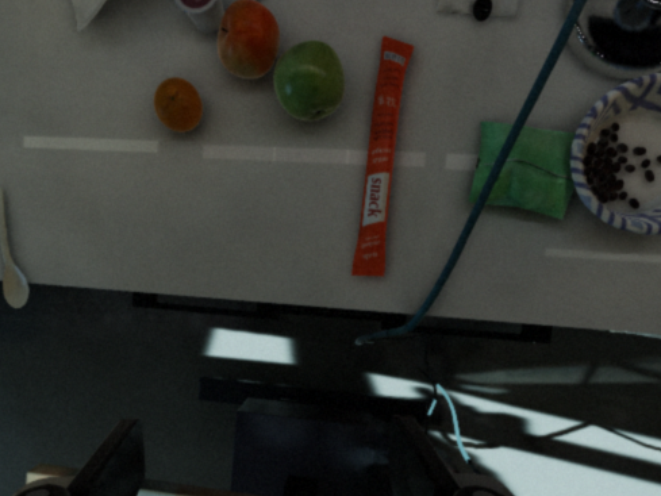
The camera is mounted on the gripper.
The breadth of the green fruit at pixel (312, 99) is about 2.7 inches.
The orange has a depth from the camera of 17.7 inches.
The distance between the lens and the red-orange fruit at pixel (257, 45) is 16.6 inches.
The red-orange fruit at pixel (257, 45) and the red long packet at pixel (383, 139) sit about 6.3 inches from each other.
